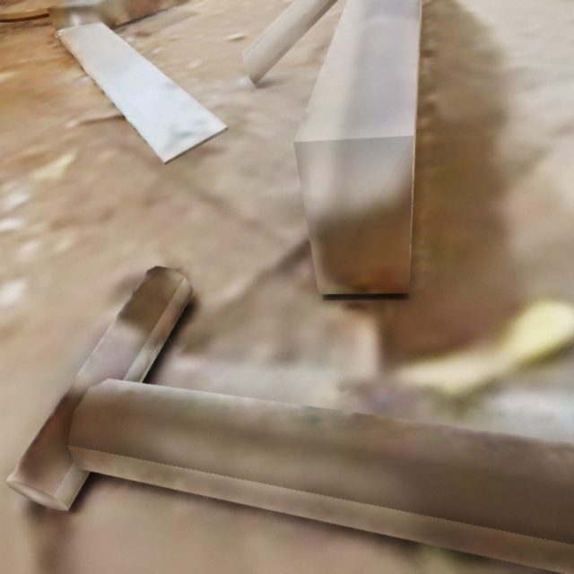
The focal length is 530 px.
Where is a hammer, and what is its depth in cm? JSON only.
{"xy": [507, 491], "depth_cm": 10.5}
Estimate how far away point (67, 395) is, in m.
0.157
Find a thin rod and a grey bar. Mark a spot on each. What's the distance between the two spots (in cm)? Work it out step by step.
Thin rod: pixel (300, 10), depth: about 26.8 cm
Grey bar: pixel (378, 138), depth: about 13.1 cm
Offset across the image: about 10.5 cm
Depth offset = 26.8 - 13.1 = 13.7 cm
Total distance = sqrt(offset across the image^2 + depth offset^2) = sqrt(10.5^2 + 13.7^2) = 17.3 cm
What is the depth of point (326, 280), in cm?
17.7
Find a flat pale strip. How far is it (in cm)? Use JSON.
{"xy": [79, 21], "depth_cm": 44.8}
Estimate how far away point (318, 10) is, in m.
0.264
